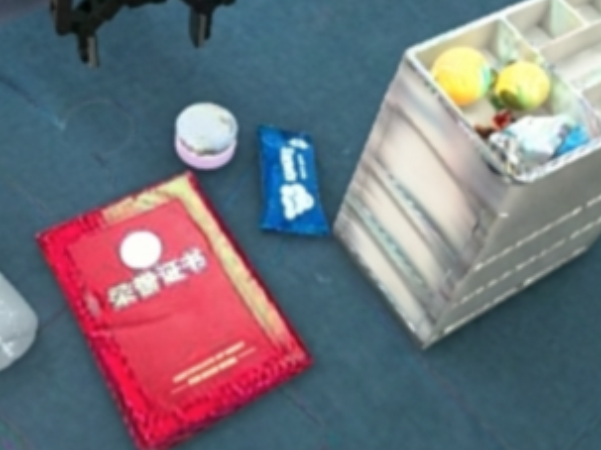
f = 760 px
Let me know the depth of the spot at (282, 183).
73 cm

distance from camera to the clear water bottle near (0, 328)?
57 cm

What's the camera's distance to the blue snack packet near (280, 171)?
74 cm

Tell me the distance between the camera and the red certificate booklet near (147, 314).
65 cm

Please tell me the depth of the spot at (280, 411) as seen from the camera.
63 cm

Identify whichever of the spot at (356, 92) and the spot at (131, 223) lies farther from the camera.
The spot at (356, 92)

